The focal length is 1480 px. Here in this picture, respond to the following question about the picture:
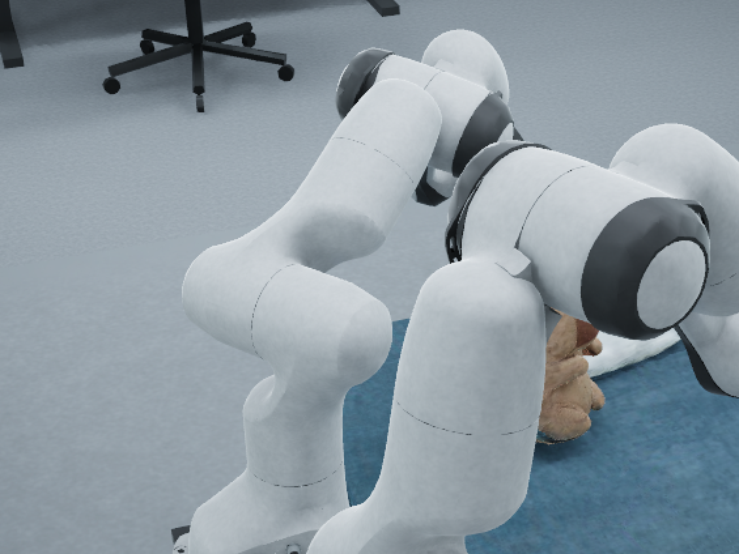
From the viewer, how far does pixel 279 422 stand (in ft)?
5.230

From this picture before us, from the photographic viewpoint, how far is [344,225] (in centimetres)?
157.8

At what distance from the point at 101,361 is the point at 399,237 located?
93.0 centimetres

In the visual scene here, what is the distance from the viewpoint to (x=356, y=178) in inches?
62.32

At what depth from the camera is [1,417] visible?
3.337m

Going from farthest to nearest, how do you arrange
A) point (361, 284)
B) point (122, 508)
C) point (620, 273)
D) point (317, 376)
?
point (361, 284), point (122, 508), point (317, 376), point (620, 273)

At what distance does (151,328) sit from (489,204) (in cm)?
263.4

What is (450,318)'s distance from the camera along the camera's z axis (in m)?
1.037

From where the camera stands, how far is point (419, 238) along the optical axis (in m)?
4.013

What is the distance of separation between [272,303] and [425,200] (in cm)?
62.6

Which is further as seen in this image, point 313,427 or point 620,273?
point 313,427

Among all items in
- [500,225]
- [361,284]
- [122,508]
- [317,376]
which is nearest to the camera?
[500,225]

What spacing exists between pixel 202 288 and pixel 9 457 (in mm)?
1764

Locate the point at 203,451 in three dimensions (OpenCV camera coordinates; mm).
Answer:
(-360, 378, 3200)

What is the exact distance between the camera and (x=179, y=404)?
335.9 centimetres

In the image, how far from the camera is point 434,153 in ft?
5.629

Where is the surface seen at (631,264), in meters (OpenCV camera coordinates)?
(0.179, -0.008, 1.007)

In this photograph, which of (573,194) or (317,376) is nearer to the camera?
(573,194)

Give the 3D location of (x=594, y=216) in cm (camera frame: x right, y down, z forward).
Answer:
(15.8, -4.3, 103.5)

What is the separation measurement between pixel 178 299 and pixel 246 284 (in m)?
2.239

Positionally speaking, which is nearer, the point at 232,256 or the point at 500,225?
the point at 500,225

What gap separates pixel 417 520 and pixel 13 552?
2017 millimetres

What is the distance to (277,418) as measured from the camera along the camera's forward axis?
159.1 centimetres
